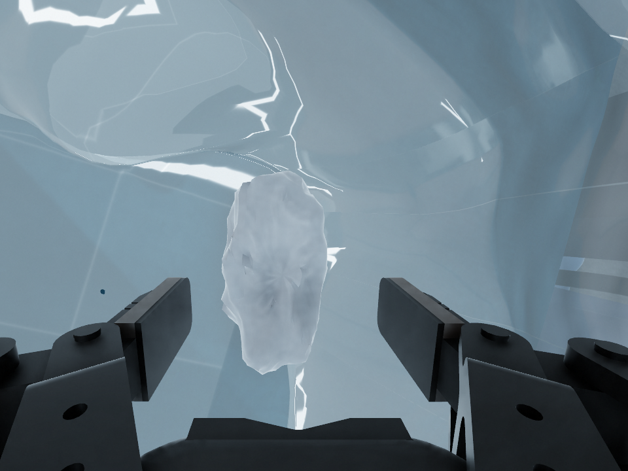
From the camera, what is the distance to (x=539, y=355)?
69 mm

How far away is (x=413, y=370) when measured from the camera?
8.4cm

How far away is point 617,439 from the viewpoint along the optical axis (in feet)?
0.195

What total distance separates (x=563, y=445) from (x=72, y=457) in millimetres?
52

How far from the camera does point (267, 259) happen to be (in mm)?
113

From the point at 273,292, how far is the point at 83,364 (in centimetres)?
7.5

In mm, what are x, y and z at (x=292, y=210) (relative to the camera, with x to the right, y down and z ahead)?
(-11, -10, 115)

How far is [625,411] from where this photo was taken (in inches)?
2.29

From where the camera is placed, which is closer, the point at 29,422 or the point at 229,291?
the point at 29,422

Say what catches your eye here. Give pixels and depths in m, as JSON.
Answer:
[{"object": "crumpled wad", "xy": [266, 290], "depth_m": 0.115}]

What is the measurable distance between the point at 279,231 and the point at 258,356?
0.053 meters

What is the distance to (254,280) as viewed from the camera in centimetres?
11.0

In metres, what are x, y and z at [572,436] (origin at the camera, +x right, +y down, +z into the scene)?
(0.028, 0.022, 0.035)

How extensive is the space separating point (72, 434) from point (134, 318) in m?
0.041

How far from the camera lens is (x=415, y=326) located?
8.3cm

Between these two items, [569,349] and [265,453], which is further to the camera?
[569,349]

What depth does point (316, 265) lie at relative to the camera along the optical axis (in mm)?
124
